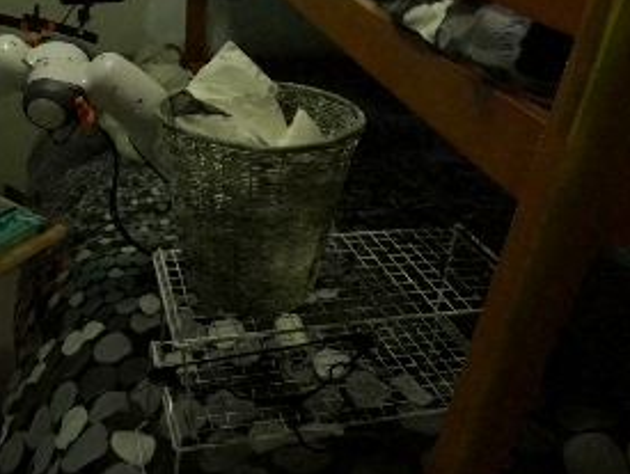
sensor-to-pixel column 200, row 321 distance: 1.45 m.
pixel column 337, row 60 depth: 2.72 m.
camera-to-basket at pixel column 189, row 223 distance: 0.86 m.
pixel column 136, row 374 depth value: 1.29 m.
